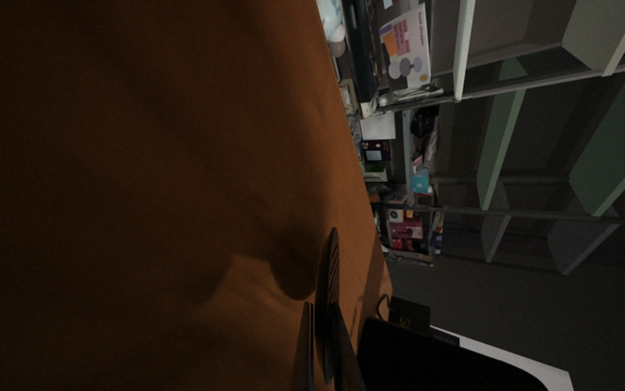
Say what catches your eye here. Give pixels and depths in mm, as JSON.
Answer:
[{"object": "long black appliance", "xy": [361, 31], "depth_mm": 865}, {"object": "dark purple carton", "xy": [381, 152], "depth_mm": 1486}, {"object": "long pinkish package", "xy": [433, 142], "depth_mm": 1294}]

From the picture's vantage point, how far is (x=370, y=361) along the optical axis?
0.37 metres

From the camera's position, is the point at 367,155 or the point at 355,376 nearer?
the point at 355,376

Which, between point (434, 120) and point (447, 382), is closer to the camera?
point (447, 382)

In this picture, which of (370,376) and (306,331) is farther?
(370,376)

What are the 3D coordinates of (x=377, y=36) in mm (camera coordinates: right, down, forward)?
(369, -902, 1105)

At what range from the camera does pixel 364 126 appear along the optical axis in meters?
1.38

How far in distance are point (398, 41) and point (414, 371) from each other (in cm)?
116.6

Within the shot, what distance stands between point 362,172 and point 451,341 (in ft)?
5.17

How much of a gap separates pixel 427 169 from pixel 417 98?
2.110 ft

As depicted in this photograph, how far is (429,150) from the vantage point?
1.34 meters

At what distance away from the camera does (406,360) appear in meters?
0.36

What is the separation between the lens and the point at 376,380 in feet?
1.16

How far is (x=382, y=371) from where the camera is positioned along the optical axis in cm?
35.9

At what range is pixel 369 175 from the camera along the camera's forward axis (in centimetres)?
202.1

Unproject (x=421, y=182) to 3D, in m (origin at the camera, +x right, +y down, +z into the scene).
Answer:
(0.860, -0.104, 1.537)

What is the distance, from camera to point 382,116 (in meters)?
1.28

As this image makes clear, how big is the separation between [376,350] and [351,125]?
135.2 cm
